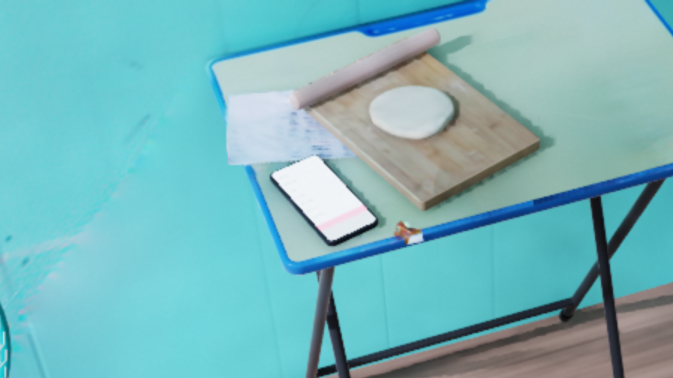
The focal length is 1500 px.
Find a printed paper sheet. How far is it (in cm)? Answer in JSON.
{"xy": [269, 119], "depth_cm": 205.4}
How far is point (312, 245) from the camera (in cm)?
188.1
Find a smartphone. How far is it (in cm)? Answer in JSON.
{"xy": [330, 218], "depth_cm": 190.1}
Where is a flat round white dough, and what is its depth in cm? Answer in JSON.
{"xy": [388, 107], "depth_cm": 202.5}
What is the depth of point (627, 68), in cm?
211.8
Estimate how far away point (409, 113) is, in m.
2.014
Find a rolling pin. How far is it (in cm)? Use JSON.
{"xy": [424, 42], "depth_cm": 210.9}
